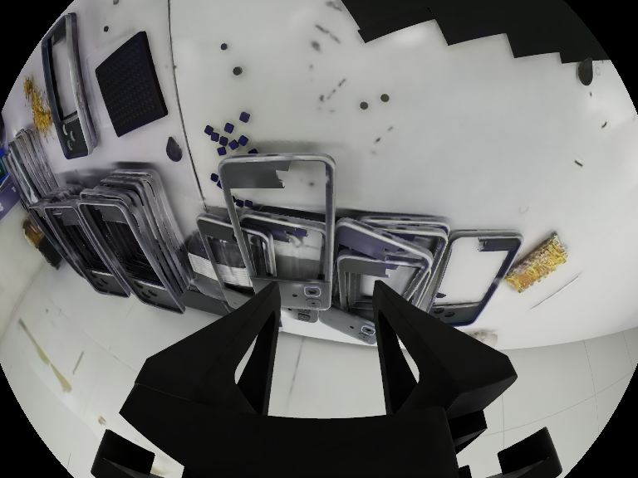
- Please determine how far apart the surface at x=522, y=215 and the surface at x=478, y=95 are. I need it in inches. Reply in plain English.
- The Euclidean distance from the surface at x=522, y=215 to the surface at x=478, y=95 measures 4.7 inches.
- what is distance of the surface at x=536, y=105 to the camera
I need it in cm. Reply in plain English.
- In this image, the depth of the surface at x=536, y=105 is roughly 9.5 centimeters.
